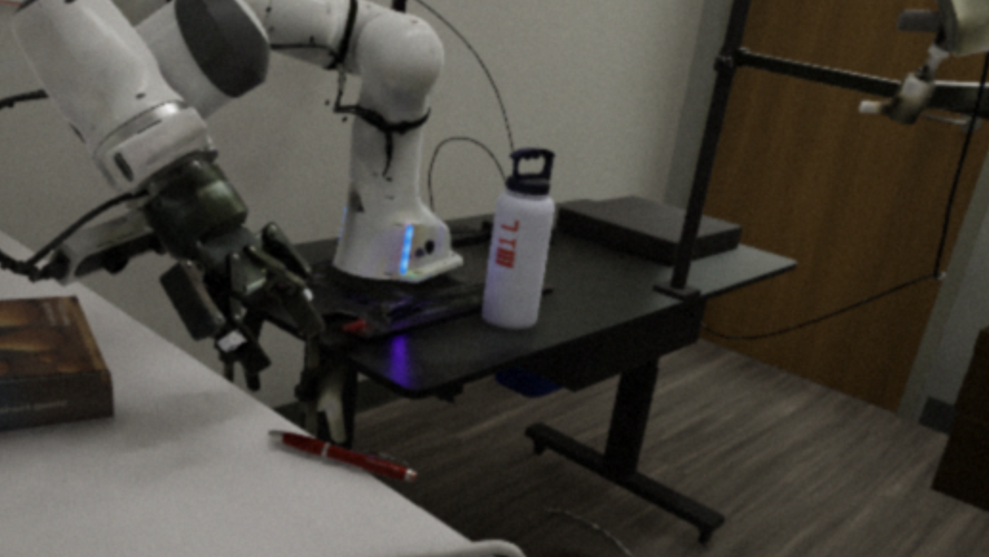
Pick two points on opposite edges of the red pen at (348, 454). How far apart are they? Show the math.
Actual size ≈ 13.3 cm
Opposite edges: (271, 430), (416, 475)
Size in the image = √((416 - 271)² + (475 - 430)²) = 152 px
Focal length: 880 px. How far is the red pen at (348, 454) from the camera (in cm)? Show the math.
Depth = focal length · actual size / size in the image = 880 · 13.3 / 152 = 77.0 cm
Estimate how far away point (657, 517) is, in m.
2.31
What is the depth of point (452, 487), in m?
2.34
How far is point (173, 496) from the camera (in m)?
0.66
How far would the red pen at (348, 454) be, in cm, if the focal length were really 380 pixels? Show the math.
Depth = focal length · actual size / size in the image = 380 · 13.3 / 152 = 33.2 cm
